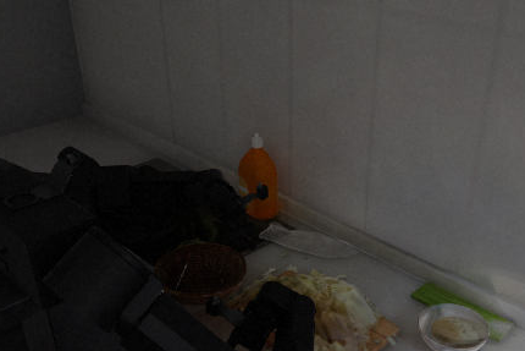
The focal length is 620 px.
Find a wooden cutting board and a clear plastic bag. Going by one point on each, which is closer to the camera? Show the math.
Wooden cutting board: pixel (382, 333), depth ~ 142.2 cm
Clear plastic bag: pixel (333, 246), depth ~ 175.1 cm
Comparison: 142.2 < 175.1
Answer: wooden cutting board
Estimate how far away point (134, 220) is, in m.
2.277
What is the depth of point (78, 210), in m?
0.945
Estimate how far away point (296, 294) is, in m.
1.180
